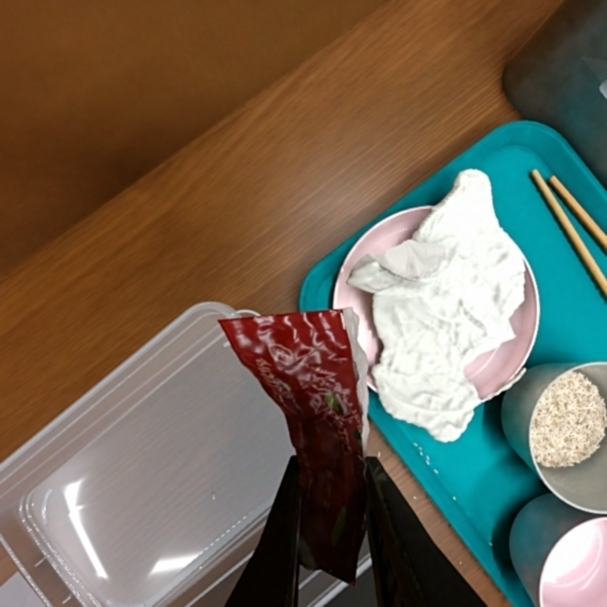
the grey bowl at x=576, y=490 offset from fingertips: Right: 22.3 centimetres; down: 14.1 centimetres; forward: 7.5 centimetres.
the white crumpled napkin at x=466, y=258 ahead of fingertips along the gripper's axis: 15.3 centimetres.
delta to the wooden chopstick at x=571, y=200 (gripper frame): Right: 25.2 centimetres; up: 8.5 centimetres; forward: 20.8 centimetres.
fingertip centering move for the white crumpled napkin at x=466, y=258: Right: 12.9 centimetres; up: 4.1 centimetres.
